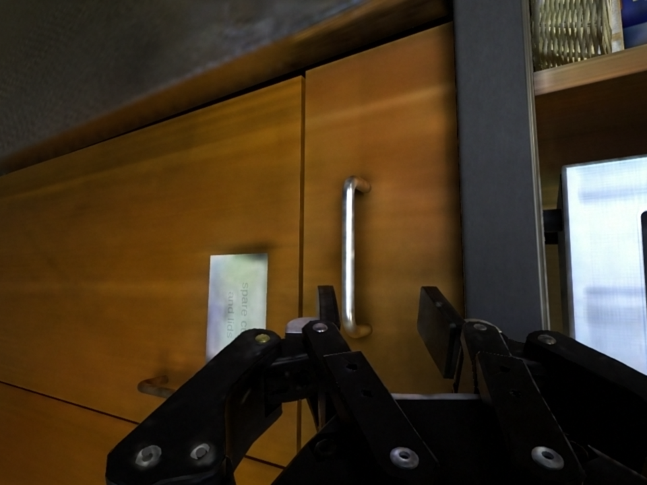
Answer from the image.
You point straight at the spot at (263,3) after moving 6 centimeters left and 17 centimeters up.
The distance from the fingertips to the spot at (264,216) is 16 centimeters.
The gripper is lined up with the spot at (106,326) once it moves 24 centimeters left and 12 centimeters down.
In the pointing direction, the distance still to close between the jaws and the spot at (263,3) is 17 centimeters.
Along the tool axis, the spot at (106,326) sits beyond the tool tip by 21 centimeters.
